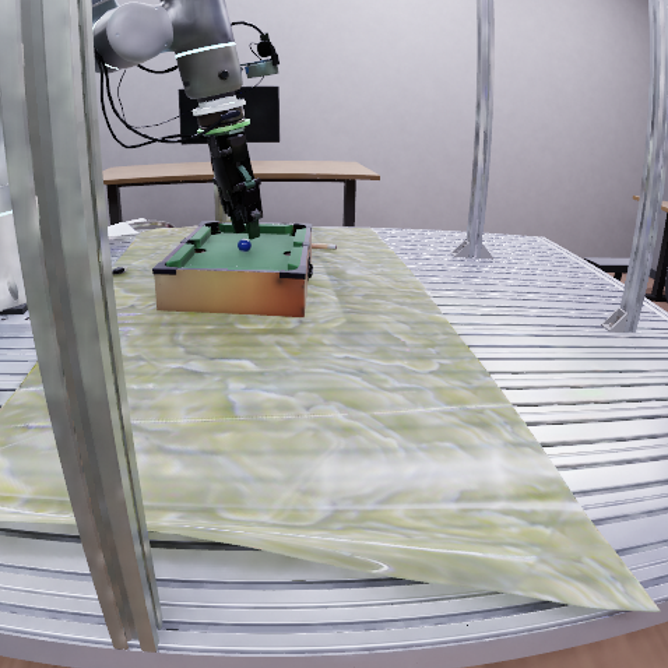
Input: Which is farther from the spot the photo was taken from, the spot at pixel <90, 503> or the mini pool table seen at <262, 271>?
Output: The mini pool table seen at <262, 271>.
Input: How far off is the spot at pixel <545, 243> from whoever took this picture in centimeters? Roughly is fine.
Output: Around 142 cm.
Input: Quick one: depth of the spot at pixel <236, 206> in centimeters? Roughly is fine.
Output: Around 87 cm.
Input: From where the camera sits, does the spot at pixel <30, 133> lie nearer than the spot at pixel <208, 51>? Answer yes or no.
Output: Yes.
Input: Is the spot at pixel <64, 220> farther from the camera than the spot at pixel <494, 657>? Answer yes or no.
Output: No.
Input: Report the point-to-point distance between the spot at pixel <208, 51> and the mini pool table seen at <262, 271>. In centimeters, please. Roughly is fine.
Output: Around 36 cm.
Input: How much is the distance from the spot at pixel <90, 503> to the spot at pixel <64, 220> in centimeters? Roughly is fine.
Output: Around 14 cm.
Input: Please compute the straight-line distance between the spot at pixel <30, 133> and the spot at pixel <494, 657>. In centimeters, please. Roughly is fine.
Output: Around 43 cm.
